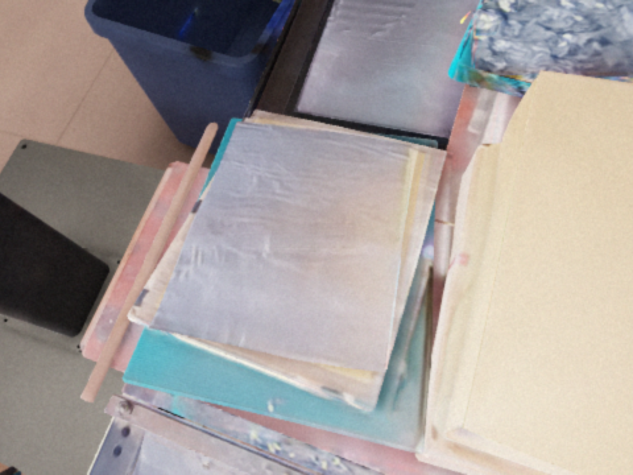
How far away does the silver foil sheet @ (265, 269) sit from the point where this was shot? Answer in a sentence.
The camera is 40.1 centimetres from the silver foil sheet @ (265, 269).
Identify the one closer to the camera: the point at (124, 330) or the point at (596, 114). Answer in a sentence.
The point at (596, 114) is nearer the lens.
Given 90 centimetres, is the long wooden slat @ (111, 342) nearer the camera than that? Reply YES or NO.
YES
